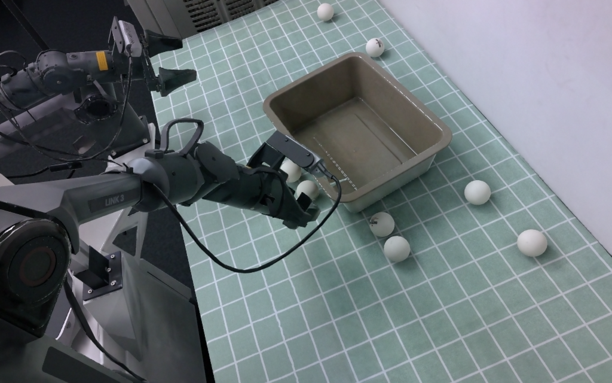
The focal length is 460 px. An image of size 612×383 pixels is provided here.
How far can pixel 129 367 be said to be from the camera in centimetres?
86.8

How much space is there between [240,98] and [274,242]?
15.38 inches

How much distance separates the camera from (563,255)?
0.685m

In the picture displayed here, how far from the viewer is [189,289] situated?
4.761 ft

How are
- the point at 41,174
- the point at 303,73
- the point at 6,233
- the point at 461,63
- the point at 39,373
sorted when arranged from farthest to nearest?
the point at 41,174 → the point at 303,73 → the point at 461,63 → the point at 39,373 → the point at 6,233

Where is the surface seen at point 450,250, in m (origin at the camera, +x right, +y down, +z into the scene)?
(0.229, 0.093, 0.727)

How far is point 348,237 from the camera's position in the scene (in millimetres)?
778

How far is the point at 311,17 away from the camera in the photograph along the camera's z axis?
3.817 feet

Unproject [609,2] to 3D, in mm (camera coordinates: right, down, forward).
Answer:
(330, -205, 501)

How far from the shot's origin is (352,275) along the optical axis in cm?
73.7

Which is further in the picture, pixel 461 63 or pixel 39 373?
pixel 461 63

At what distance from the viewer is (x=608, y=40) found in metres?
0.523

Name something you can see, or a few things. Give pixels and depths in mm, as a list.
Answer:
- white table tennis ball (533, 243): 668 mm
- brown box (364, 115): 927 mm

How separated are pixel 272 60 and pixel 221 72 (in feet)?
0.420

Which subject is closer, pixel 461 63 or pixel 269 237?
pixel 269 237

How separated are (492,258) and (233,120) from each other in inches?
23.24

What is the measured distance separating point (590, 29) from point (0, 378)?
2.234 feet

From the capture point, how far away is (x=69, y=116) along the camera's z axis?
0.876m
